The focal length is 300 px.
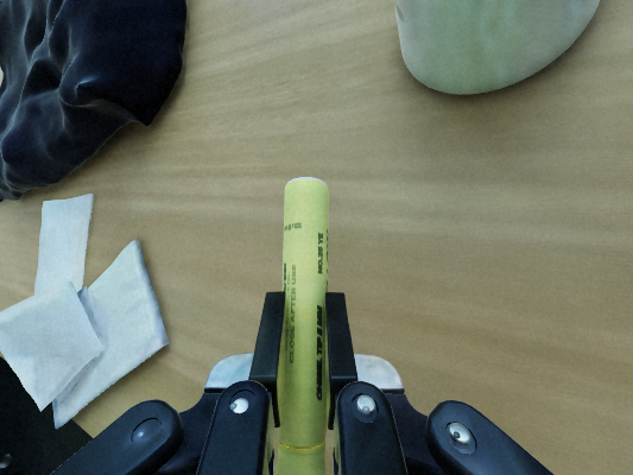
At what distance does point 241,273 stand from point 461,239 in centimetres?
15.8

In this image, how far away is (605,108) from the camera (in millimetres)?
143

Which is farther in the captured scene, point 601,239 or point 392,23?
point 392,23

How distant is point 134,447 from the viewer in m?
0.06

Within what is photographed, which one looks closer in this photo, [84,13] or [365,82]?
[365,82]

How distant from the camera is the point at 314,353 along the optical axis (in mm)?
99

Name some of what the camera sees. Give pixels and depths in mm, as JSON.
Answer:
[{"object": "dark blue cloth", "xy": [32, 140], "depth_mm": 367}, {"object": "paper towel", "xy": [68, 337], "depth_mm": 303}]

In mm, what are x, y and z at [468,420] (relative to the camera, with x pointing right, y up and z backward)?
(32, -39, -64)

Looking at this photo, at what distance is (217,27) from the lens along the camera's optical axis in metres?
0.29

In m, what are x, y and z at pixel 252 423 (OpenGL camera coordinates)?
(-0.013, -0.039, -0.062)

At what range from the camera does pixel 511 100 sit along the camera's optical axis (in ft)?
0.53

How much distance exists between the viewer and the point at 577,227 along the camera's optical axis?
142mm

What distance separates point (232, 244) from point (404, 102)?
163mm

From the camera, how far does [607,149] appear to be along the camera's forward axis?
141 mm

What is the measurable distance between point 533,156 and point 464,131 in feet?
0.12

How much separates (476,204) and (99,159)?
426 millimetres

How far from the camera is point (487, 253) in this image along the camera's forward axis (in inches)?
6.23

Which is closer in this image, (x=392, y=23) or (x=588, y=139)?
(x=588, y=139)
